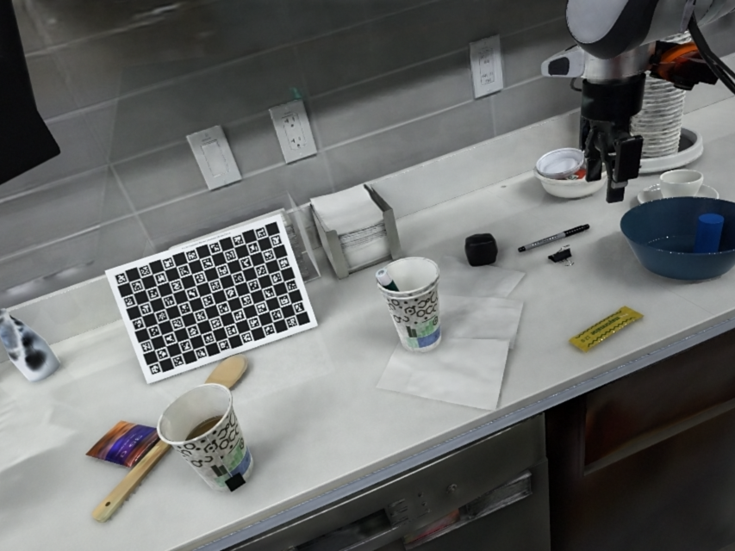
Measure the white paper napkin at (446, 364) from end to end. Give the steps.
True size ~ 16.5 cm
Edge pixels: (392, 354), (503, 375)
Size in pixels = sqrt((503 - 392)**2 + (375 - 354)**2) = 113 px
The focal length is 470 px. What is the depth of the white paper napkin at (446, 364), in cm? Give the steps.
Depth = focal length * true size / size in pixels = 470 * 16.5 / 113 = 68.6 cm
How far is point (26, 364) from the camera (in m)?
0.869
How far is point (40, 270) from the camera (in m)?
0.948
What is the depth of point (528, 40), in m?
1.011
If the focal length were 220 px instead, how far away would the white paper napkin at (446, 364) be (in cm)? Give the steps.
Depth = focal length * true size / size in pixels = 220 * 16.5 / 113 = 32.1 cm
